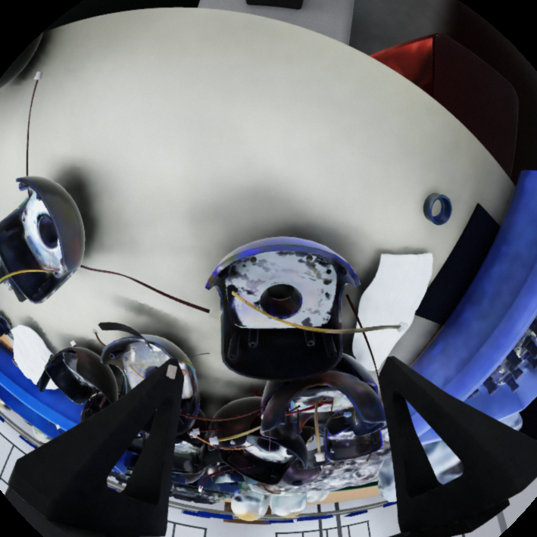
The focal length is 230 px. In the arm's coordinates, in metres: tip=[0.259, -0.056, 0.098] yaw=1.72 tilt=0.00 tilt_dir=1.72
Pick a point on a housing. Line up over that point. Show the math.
Housing: pixel (295, 326)
Going straight down, the gripper lands at: (279, 289)
Error right in the picture ≈ 0.006 m
Error up in the picture ≈ 0.011 m, ignoring height (the point only appears below the landing spot because of the viewpoint)
Picture right, in the arm's axes = (cos(yaw), sin(yaw)) = (cos(1.72), sin(1.72)) = (-0.149, 0.989)
Picture up, in the arm's axes = (-sin(yaw), cos(yaw)) = (-0.989, -0.149)
Move = error right × picture right + error up × picture up = 0.006 × (-0.149, 0.989) + 0.011 × (-0.989, -0.149) = (-0.012, 0.004) m
Goal = tip + move = (0.259, -0.056) + (-0.012, 0.004) = (0.247, -0.052) m
Length of the move = √((-0.012)² + 0.004²) = 0.013 m
Already lined up (within 0.02 m)? 0.013 < 0.02, so yes
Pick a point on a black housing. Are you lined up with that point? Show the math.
Black housing: pixel (24, 250)
Going straight down, the gripper lands at: (279, 289)
Error right in the picture ≈ -0.191 m
Error up in the picture ≈ 0.047 m
Picture right, in the arm's axes = (cos(yaw), sin(yaw)) = (cos(1.72), sin(1.72)) = (-0.149, 0.989)
Picture up, in the arm's axes = (-sin(yaw), cos(yaw)) = (-0.989, -0.149)
Move = error right × picture right + error up × picture up = -0.191 × (-0.149, 0.989) + 0.047 × (-0.989, -0.149) = (-0.018, -0.196) m
Goal = tip + move = (0.259, -0.056) + (-0.018, -0.196) = (0.241, -0.252) m
Length of the move = √((-0.018)² + (-0.196)²) = 0.197 m
Lined up (within 0.02 m)? 0.197 ≥ 0.02, so no
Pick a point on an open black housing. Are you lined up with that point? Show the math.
Open black housing: pixel (73, 373)
Going straight down, the gripper lands at: (279, 289)
Error right in the picture ≈ -0.225 m
Error up in the picture ≈ -0.099 m
Picture right, in the arm's axes = (cos(yaw), sin(yaw)) = (cos(1.72), sin(1.72)) = (-0.149, 0.989)
Picture up, in the arm's axes = (-sin(yaw), cos(yaw)) = (-0.989, -0.149)
Move = error right × picture right + error up × picture up = -0.225 × (-0.149, 0.989) + (-0.099) × (-0.989, -0.149) = (0.131, -0.208) m
Goal = tip + move = (0.259, -0.056) + (0.131, -0.208) = (0.390, -0.264) m
Length of the move = √(0.131² + (-0.208)²) = 0.246 m
Lined up (within 0.02 m)? 0.246 ≥ 0.02, so no
